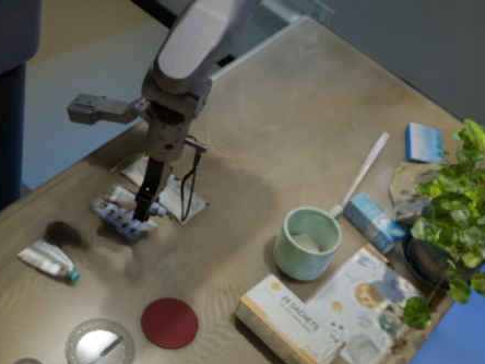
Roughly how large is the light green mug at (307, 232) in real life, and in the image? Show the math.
Real size ≈ 12.3 cm
Edge pixels: (306, 279), (309, 206)
Apparent size = √((309 - 306)² + (279 - 206)²) = 73 px
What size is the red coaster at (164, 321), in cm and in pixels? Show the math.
Real size ≈ 8.8 cm
Edge pixels: (144, 310), (195, 336)
Apparent size = √((195 - 144)² + (336 - 310)²) = 57 px
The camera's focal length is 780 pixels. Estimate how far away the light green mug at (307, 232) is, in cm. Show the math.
Distance from the camera = focal length · real size / apparent size = 780 · 12.3 / 73 = 131.4 cm
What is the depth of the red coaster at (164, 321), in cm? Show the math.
Distance from the camera = focal length · real size / apparent size = 780 · 8.8 / 57 = 120.4 cm
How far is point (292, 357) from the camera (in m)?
1.191
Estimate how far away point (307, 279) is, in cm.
132.1
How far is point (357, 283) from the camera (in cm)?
134.9
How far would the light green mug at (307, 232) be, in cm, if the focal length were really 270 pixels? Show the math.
Distance from the camera = focal length · real size / apparent size = 270 · 12.3 / 73 = 45.5 cm
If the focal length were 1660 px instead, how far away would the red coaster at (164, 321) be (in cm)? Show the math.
Distance from the camera = focal length · real size / apparent size = 1660 · 8.8 / 57 = 256.3 cm
